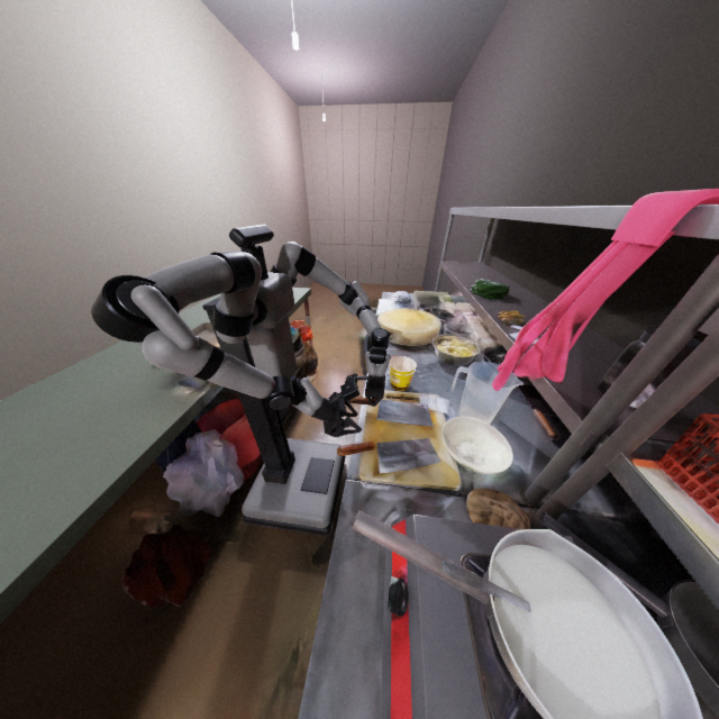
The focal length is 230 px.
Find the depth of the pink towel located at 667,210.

approx. 345 mm

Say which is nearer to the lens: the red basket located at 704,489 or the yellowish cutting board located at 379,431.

the red basket

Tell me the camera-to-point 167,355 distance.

approx. 352 mm

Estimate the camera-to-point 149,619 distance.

approx. 980 mm

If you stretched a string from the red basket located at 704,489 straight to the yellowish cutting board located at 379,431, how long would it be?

approx. 638 mm

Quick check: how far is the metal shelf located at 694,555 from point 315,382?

approx. 2210 mm

